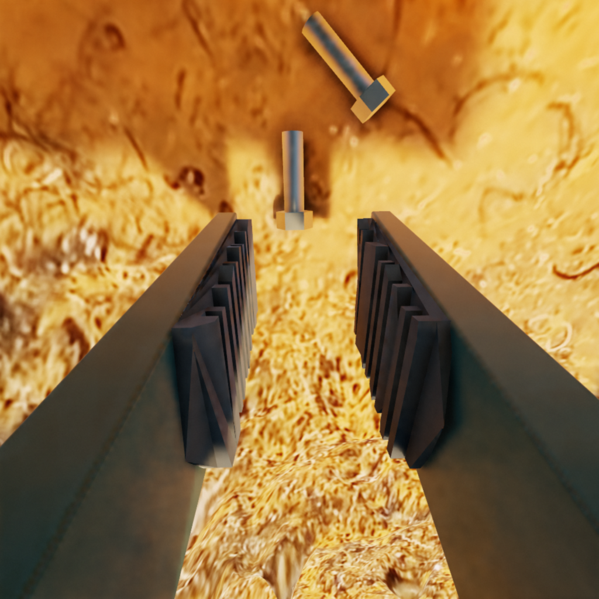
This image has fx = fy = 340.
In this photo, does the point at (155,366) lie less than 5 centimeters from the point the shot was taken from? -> yes
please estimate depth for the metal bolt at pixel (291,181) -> 10.0 centimeters
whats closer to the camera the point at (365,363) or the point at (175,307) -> the point at (175,307)
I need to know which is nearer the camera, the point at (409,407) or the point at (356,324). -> the point at (409,407)
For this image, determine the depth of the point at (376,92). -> 8.7 centimeters
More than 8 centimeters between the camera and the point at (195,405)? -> no
